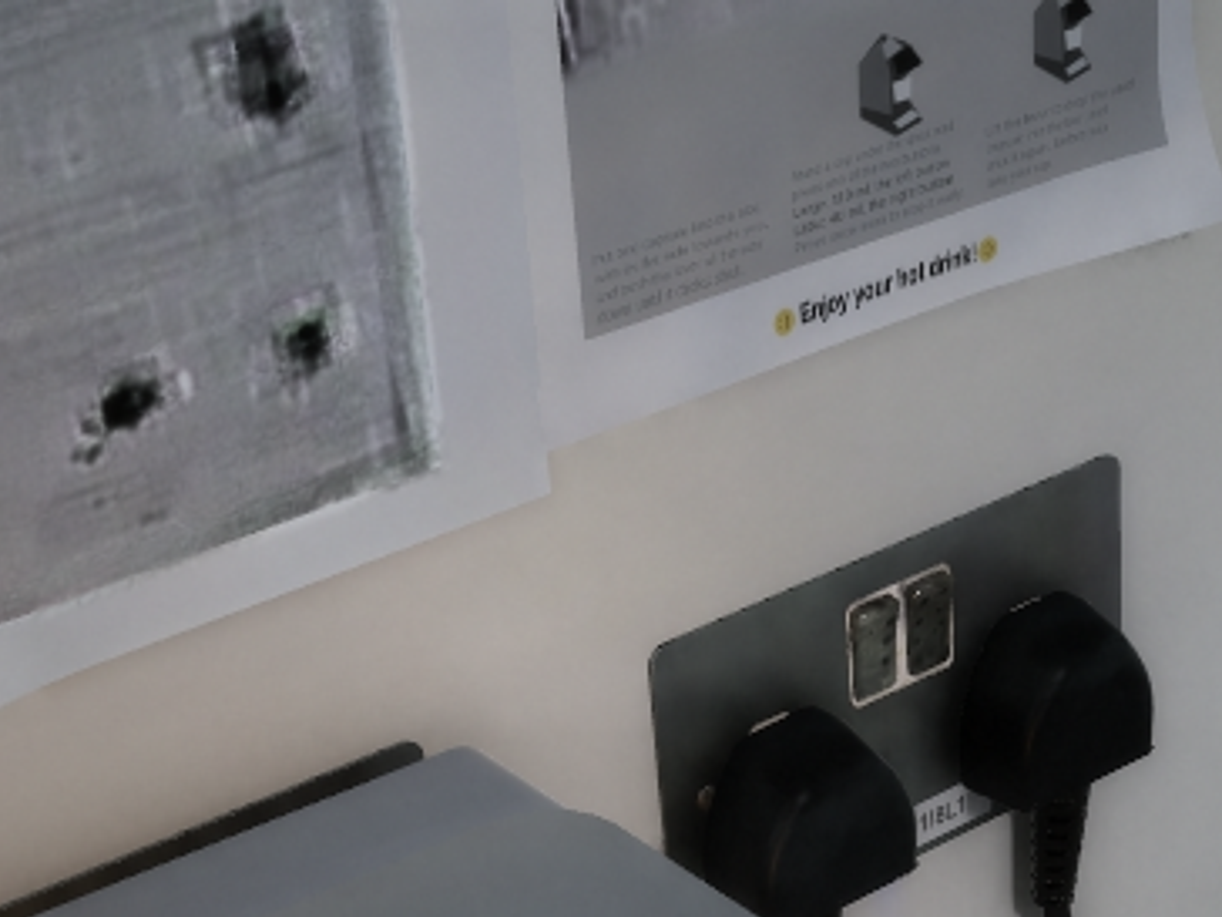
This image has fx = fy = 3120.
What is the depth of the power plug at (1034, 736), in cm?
79.0
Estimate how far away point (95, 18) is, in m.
0.560
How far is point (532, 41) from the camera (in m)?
0.621
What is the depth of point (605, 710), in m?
0.694
